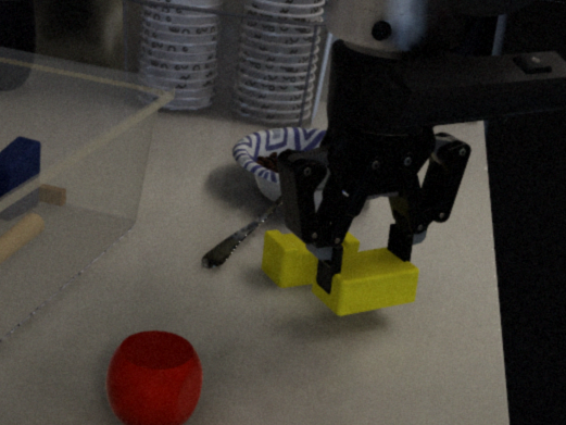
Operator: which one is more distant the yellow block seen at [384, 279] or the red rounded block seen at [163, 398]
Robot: The yellow block.
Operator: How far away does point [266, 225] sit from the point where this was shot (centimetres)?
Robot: Approximately 87.2 centimeters.
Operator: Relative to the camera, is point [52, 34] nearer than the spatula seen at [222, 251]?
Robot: Nope.
